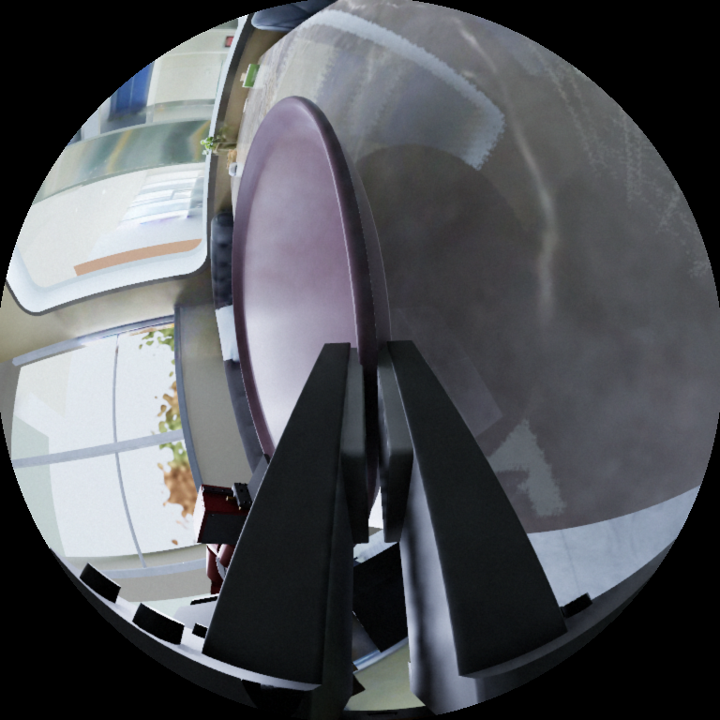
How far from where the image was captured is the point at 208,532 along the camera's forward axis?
227 mm

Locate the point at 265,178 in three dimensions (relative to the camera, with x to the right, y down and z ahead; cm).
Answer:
(-8.2, -15.8, 16.7)

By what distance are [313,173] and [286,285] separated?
0.069 m

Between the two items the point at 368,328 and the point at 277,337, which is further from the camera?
the point at 277,337

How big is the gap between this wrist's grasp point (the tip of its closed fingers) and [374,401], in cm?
1.4

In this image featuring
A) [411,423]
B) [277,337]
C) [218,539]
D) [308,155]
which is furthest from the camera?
[218,539]

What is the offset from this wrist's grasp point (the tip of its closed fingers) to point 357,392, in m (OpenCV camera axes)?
(-0.003, -0.003, -0.025)

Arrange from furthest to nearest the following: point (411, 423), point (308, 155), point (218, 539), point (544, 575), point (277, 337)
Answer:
point (218, 539)
point (277, 337)
point (308, 155)
point (411, 423)
point (544, 575)

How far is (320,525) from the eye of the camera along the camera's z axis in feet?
0.062

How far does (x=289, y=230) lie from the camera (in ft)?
0.415

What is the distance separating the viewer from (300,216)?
110 mm

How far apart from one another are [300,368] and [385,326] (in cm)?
9.0

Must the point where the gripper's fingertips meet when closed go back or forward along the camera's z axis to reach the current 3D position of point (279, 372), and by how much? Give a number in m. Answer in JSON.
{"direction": "forward", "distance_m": 0.122}

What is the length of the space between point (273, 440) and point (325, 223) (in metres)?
0.274

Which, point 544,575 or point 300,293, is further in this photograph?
point 300,293

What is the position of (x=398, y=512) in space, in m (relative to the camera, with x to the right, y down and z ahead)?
(0.006, 0.024, 0.034)

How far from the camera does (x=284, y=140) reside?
0.394 feet

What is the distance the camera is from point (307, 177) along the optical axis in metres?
0.097

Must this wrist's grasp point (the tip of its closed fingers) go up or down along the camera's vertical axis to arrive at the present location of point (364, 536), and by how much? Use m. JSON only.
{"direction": "down", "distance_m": 0.023}

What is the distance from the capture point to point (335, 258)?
8.7cm

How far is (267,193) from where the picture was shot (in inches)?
6.44

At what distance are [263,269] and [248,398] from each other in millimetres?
209

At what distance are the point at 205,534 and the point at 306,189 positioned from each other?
0.376 meters

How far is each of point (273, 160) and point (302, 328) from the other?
14.7cm

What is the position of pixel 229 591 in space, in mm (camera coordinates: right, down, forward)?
(-10, 18, 12)

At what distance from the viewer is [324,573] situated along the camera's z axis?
14 mm

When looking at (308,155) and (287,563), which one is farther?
(308,155)
